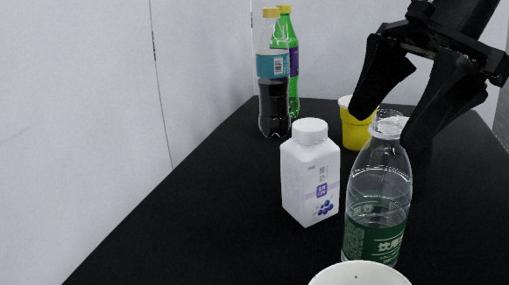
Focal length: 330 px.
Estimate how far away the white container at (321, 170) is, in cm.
40.6
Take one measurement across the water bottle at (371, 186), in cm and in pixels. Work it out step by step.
Actual size ≈ 5.7 cm
Opposite edges: (347, 183), (411, 191)
Apparent size = √((411 − 347)² + (191 − 183)²) = 64 px
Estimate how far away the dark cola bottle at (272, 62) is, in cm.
60.5
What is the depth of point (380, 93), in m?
0.30
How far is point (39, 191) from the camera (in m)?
0.26
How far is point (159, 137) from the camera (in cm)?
48.8
